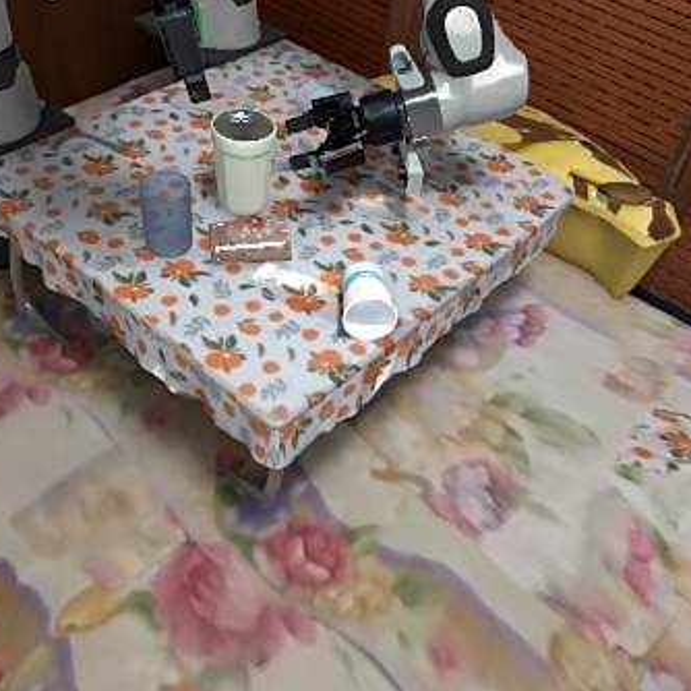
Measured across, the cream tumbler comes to 76 mm.
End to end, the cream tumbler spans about 150 mm.
